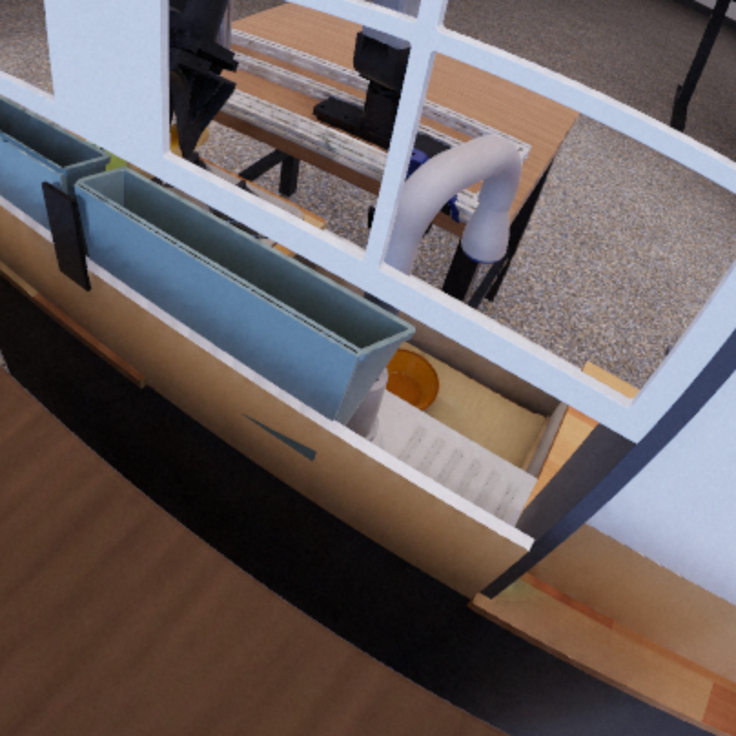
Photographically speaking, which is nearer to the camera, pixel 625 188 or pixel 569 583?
pixel 569 583

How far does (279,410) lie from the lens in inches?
15.64

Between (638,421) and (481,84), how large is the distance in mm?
910

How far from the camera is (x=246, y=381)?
39.6 centimetres

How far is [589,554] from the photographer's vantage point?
1.278ft

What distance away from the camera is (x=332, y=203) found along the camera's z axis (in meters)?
1.546

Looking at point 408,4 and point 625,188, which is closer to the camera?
point 408,4

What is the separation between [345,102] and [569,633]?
0.735 meters

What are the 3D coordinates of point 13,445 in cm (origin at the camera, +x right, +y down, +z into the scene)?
(-18.0, 4.5, 27.2)

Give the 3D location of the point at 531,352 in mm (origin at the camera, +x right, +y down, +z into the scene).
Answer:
(72, -6, 260)

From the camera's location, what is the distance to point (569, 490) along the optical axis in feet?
1.139

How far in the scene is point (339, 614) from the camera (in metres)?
0.620

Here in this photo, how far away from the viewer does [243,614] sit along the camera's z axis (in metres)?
0.251

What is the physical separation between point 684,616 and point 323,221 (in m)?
0.529

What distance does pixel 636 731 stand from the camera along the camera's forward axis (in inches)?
18.23

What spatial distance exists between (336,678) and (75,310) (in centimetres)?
39.5

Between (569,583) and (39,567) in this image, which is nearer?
(39,567)
